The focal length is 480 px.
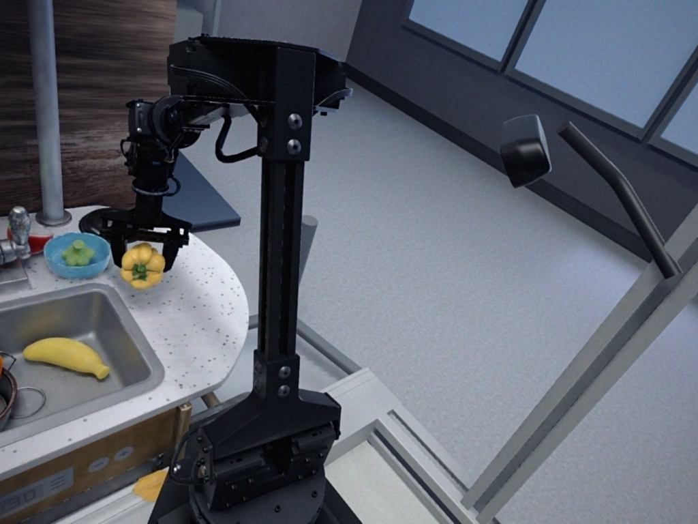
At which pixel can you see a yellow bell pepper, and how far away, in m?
(149,270), 0.571 m

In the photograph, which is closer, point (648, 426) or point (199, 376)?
point (199, 376)

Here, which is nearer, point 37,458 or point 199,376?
point 37,458

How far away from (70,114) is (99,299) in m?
0.257

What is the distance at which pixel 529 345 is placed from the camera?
1.749 metres

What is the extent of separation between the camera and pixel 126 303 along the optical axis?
0.614 metres

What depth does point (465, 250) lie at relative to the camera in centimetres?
219.5

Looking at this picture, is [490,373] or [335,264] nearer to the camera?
[490,373]

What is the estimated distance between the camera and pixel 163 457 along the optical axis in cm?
58.8

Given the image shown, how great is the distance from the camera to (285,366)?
1.040 ft

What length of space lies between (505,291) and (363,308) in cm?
70.2

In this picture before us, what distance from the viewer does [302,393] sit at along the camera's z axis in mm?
349

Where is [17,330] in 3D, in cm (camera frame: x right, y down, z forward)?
(-39.4, 8.1, 57.2)

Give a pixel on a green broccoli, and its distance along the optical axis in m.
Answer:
[76, 253], 0.615 m

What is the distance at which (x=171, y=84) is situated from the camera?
29.1 centimetres

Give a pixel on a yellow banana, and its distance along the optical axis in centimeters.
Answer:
(45, 348), 57.2 centimeters

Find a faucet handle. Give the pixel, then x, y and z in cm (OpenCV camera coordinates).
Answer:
[20, 226], at (-37.3, -4.0, 54.7)

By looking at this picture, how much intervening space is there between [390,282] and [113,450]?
1368mm

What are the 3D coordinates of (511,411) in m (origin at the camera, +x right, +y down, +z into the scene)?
(0.491, 0.450, 1.454)

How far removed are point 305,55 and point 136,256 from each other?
38.3 cm

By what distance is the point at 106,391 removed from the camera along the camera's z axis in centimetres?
58.1
